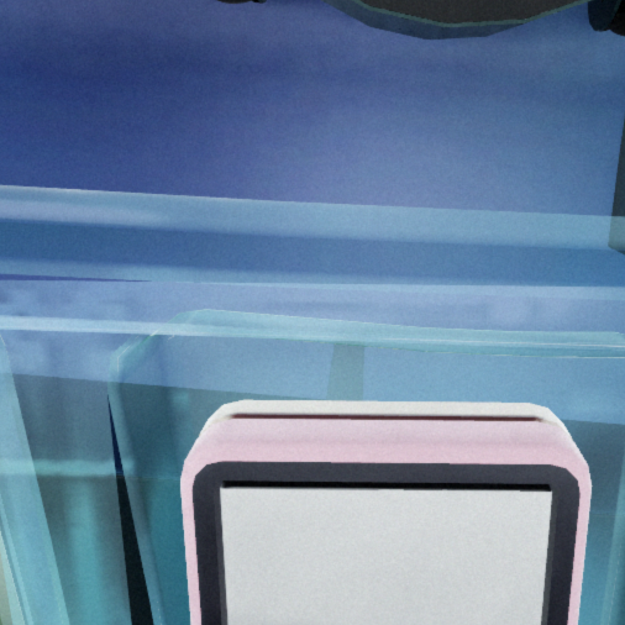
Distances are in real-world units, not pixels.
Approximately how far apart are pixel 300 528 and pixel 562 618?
37 mm

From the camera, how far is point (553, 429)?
93 millimetres

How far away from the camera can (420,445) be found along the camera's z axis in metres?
0.089

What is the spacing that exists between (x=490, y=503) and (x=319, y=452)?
0.022 m

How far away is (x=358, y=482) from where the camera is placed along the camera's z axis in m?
0.091

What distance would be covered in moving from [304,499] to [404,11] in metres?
0.558

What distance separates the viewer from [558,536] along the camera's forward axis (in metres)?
0.089

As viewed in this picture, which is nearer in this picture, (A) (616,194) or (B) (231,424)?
(B) (231,424)

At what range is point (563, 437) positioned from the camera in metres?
0.091

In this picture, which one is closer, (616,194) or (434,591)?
(434,591)

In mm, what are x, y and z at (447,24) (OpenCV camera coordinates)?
(109, -231, 577)

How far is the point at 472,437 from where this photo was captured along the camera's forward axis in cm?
9.0

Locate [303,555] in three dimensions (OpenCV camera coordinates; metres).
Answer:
(-0.001, 0.031, 0.092)

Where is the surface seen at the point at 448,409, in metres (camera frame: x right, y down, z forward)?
(0.019, 0.014, 0.099)

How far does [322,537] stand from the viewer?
0.092 metres

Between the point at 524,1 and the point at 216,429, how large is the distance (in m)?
0.568

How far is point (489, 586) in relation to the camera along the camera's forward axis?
0.300 feet

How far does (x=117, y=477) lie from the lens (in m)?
0.115
